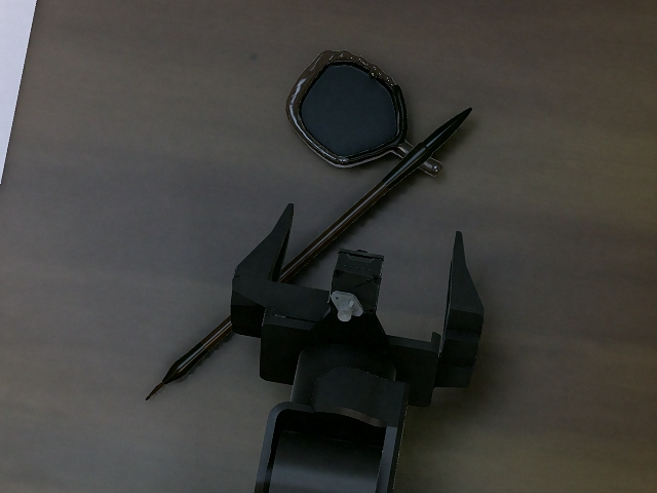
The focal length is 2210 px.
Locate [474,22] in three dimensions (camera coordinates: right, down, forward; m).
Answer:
(0.094, -0.144, 1.420)

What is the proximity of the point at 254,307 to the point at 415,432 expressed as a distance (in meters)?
0.154

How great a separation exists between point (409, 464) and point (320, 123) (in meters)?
0.221

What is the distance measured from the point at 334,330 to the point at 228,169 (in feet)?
0.663

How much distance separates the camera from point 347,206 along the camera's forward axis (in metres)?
1.398

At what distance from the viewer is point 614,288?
1386 millimetres

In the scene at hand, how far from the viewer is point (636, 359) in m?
1.377

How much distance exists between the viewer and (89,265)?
1392mm

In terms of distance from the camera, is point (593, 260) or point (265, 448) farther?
point (593, 260)

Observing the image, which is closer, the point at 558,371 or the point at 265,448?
the point at 265,448

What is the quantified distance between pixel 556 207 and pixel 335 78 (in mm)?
162

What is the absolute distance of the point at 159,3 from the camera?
56.10 inches

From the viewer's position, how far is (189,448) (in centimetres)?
136.9

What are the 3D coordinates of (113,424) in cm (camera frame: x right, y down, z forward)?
(-13.3, 11.1, 137.2)

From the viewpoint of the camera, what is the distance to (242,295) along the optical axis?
126.1 cm

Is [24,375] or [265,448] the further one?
[24,375]

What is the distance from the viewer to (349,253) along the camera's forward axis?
3.939ft
